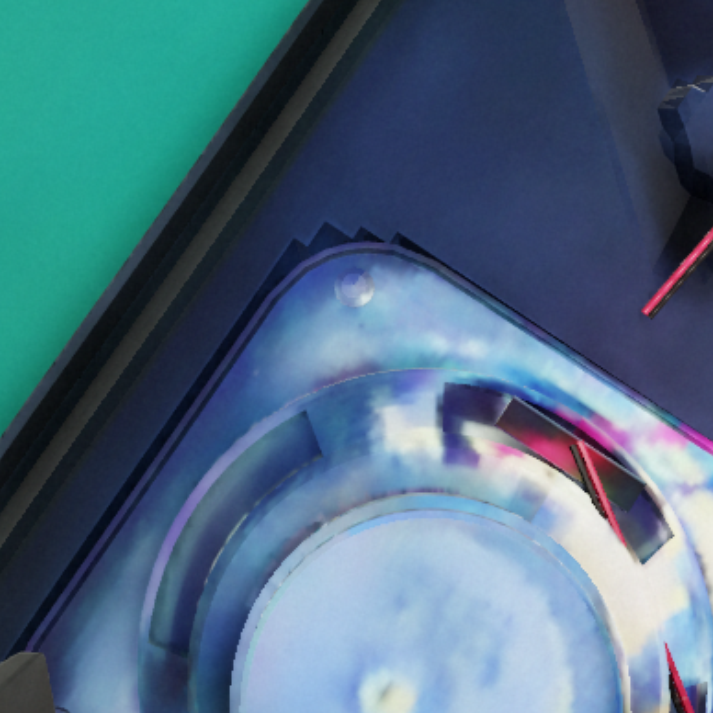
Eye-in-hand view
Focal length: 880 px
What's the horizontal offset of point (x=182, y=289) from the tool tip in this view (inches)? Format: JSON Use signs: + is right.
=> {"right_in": -1.4}
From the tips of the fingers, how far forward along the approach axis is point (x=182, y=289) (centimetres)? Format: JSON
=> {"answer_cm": 5.1}
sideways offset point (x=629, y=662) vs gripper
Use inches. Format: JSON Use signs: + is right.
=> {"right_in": 1.2}
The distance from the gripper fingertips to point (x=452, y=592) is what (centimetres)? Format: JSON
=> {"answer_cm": 1.4}
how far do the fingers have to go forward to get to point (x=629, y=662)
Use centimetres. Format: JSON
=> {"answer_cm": 1.1}
